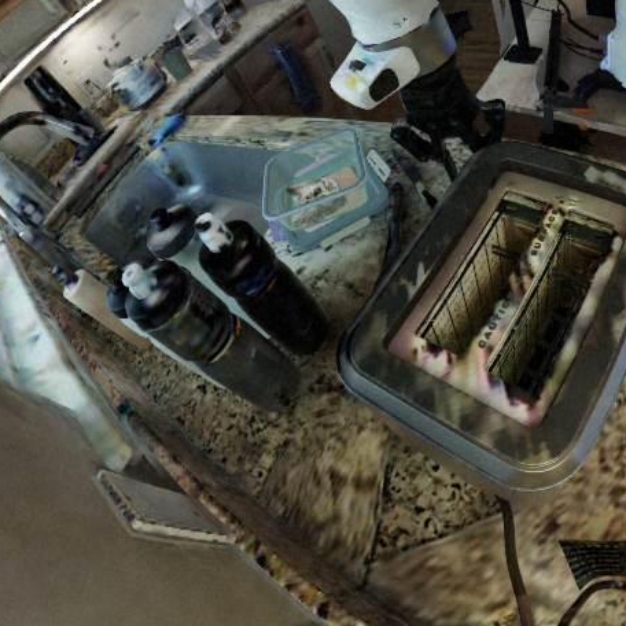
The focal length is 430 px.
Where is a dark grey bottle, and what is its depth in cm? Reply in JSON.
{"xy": [184, 335], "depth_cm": 35.7}
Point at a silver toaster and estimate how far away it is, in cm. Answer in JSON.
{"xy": [574, 264], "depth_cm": 34.5}
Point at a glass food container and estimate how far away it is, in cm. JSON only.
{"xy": [327, 155], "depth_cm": 68.3}
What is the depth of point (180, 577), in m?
0.225
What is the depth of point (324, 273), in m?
0.600
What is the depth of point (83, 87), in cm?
150.8
